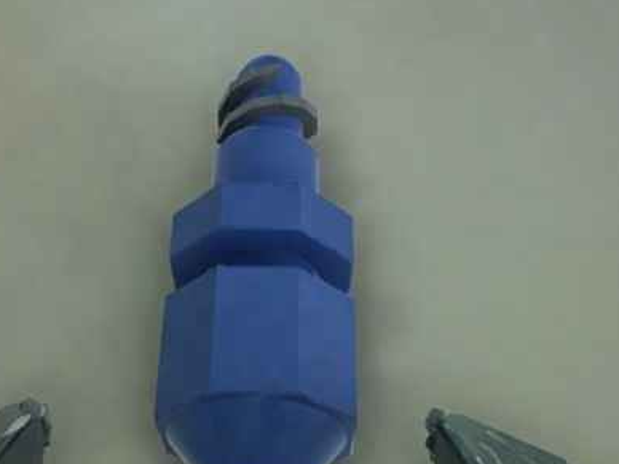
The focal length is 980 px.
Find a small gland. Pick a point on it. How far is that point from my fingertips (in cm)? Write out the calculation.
Where the fingertips would meet: at (228, 422), depth ≈ 10.1 cm
Small gland: at (284, 354), depth ≈ 10.3 cm
Ahead = object depth - fingertip depth = 10.3 - 10.1 = 0.2 cm
Right of the fingertips ≈ 0.6 cm
Down from the fingertips ≈ -0.7 cm
Distance = sqrt(ahead^2 + right^2 + down^2) = sqrt(0.2^2 + 0.6^2 + (-0.7)^2) = 0.9 cm
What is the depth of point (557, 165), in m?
0.145
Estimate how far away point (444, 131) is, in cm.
14.8
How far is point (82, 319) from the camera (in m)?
0.132
